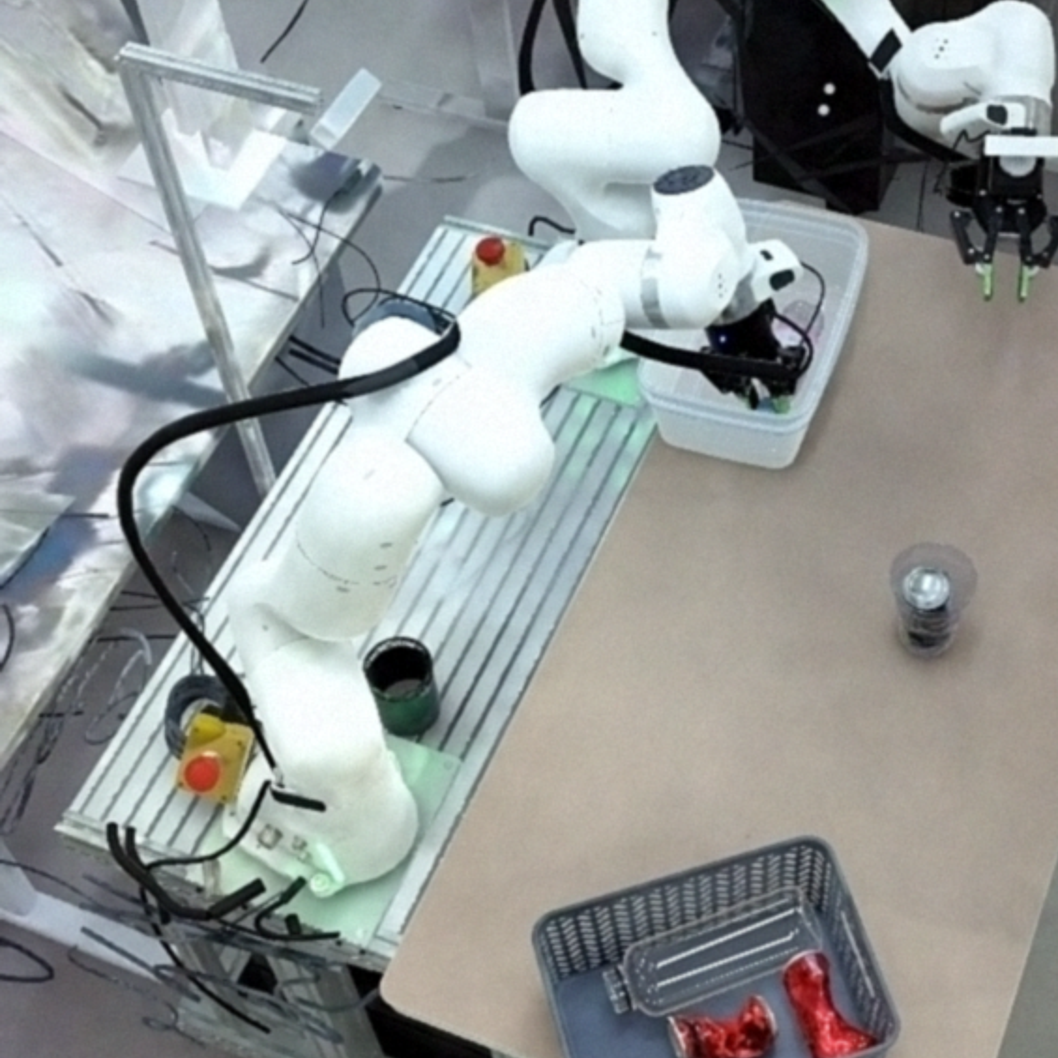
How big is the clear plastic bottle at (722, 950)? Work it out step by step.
True span ≈ 21.6 cm
Opposite edges: (609, 994), (814, 915)
Apparent span = √((814 - 609)² + (994 - 915)²) = 220 px
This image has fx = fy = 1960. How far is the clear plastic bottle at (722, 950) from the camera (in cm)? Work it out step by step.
Depth = focal length × true span / apparent span = 1960 × 21.6 / 220 = 192.4 cm
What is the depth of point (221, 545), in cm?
341.5
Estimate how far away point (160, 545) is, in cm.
342.4
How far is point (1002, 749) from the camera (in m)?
2.114
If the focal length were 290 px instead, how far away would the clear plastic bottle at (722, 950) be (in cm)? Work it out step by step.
Depth = focal length × true span / apparent span = 290 × 21.6 / 220 = 28.5 cm
